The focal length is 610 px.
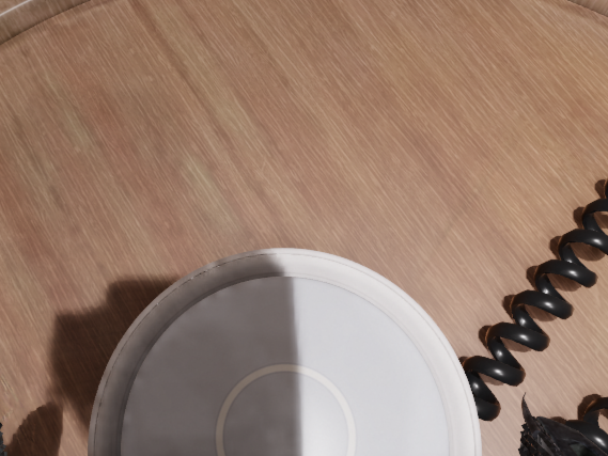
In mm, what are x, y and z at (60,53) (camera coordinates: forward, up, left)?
(207, 60, 84)

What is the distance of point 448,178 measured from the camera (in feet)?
0.65

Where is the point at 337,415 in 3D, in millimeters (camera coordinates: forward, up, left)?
(113, -35, -6)

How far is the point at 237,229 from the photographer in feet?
0.62

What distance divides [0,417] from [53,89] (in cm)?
10.6

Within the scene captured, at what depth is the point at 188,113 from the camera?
0.663 feet

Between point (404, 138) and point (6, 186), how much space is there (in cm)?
12.9

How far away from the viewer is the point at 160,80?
206 millimetres

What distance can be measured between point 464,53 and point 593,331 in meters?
0.10

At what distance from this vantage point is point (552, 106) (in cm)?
20.9

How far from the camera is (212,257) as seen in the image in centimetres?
18.7

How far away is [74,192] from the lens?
191 millimetres

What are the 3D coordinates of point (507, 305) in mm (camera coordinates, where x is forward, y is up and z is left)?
(186, -23, -60)

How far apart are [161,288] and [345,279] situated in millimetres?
73

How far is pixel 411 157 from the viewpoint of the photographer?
20.1 cm

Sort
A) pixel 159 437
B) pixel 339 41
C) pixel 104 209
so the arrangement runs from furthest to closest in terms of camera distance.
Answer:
1. pixel 339 41
2. pixel 104 209
3. pixel 159 437

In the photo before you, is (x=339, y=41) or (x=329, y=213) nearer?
(x=329, y=213)

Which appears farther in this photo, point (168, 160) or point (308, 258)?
point (168, 160)

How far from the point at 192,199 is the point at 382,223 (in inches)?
2.36

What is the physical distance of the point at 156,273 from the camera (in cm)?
18.4

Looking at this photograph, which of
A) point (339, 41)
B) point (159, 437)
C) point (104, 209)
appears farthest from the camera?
point (339, 41)

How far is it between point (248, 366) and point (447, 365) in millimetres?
41

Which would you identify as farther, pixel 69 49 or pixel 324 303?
pixel 69 49
